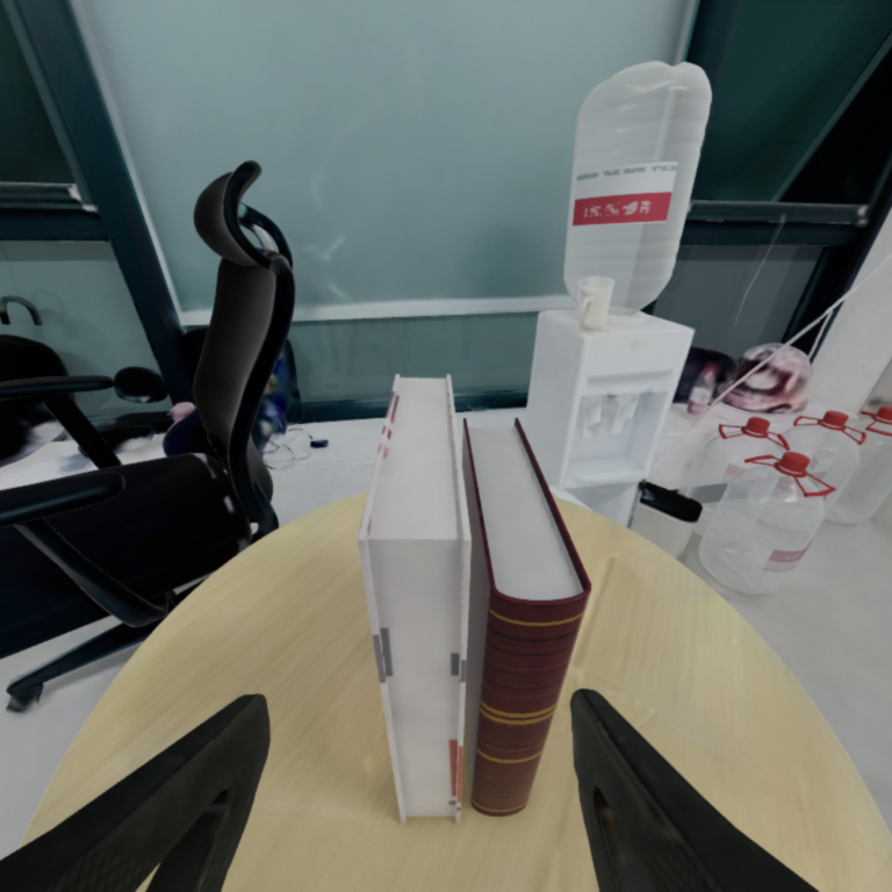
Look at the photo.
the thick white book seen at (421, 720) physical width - 4 centimeters
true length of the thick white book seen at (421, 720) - 29 centimeters
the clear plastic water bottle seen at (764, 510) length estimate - 48 centimeters
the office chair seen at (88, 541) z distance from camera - 79 centimeters
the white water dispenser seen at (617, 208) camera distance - 81 centimeters
